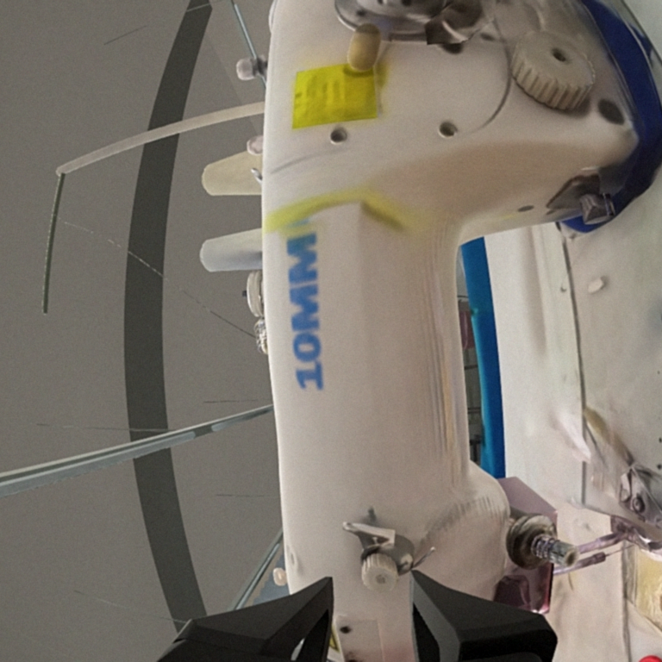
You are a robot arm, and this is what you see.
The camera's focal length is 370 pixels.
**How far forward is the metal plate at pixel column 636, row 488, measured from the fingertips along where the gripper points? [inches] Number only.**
3.7

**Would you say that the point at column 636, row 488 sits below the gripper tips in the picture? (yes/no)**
No

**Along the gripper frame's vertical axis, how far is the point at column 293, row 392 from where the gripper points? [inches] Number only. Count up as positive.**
2.9

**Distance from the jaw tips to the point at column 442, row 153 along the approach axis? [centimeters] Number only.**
2.1

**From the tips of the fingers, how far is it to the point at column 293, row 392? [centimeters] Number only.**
8.5

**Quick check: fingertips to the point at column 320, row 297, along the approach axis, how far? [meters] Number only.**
0.020

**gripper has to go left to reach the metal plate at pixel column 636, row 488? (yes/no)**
No

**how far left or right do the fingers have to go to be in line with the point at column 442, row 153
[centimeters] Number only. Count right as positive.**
3.2

